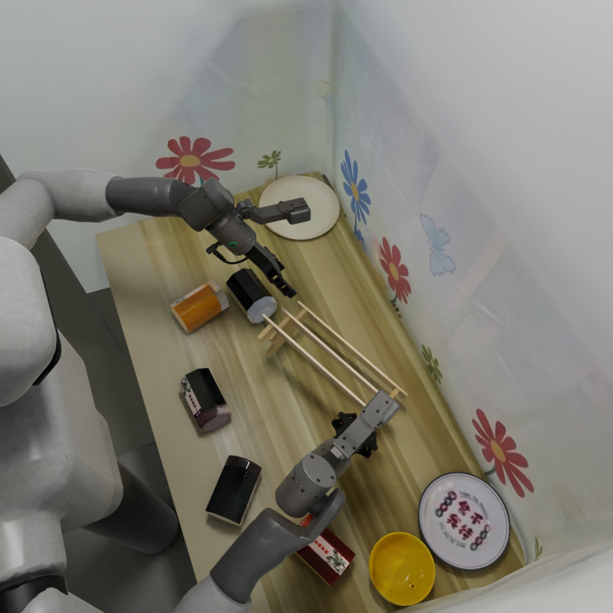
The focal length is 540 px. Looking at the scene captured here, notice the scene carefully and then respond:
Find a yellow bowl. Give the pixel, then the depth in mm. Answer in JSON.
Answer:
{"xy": [394, 564], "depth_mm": 1031}

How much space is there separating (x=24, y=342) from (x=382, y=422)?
0.534 meters

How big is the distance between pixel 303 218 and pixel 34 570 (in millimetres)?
663

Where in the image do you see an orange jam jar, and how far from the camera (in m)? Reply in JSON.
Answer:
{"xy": [197, 315], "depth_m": 1.206}

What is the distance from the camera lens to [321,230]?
139.3cm

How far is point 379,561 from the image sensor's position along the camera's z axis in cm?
102.8

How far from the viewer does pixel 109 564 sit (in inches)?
56.95

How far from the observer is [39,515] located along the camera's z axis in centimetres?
55.2

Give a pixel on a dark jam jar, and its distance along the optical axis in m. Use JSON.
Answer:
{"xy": [236, 482], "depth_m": 1.025}

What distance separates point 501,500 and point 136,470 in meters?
1.014

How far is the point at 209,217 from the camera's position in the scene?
0.891 meters

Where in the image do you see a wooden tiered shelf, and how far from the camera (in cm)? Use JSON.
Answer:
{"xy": [284, 330], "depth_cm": 114.2}

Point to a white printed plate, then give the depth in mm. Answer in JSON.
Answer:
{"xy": [449, 518], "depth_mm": 1071}

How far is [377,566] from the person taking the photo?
102.2 centimetres

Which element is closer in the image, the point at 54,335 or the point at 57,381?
the point at 54,335

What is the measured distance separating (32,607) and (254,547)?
0.976 feet

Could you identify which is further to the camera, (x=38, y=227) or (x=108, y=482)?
(x=38, y=227)

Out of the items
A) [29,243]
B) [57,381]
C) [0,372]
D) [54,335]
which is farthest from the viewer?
[29,243]

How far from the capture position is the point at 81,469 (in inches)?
23.43

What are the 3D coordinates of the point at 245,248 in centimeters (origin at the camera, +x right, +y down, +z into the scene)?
(-10.9, -10.4, 97.1)

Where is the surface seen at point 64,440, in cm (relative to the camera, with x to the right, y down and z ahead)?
(-25.6, 14.2, 57.3)

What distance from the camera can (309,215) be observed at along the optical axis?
3.196 feet
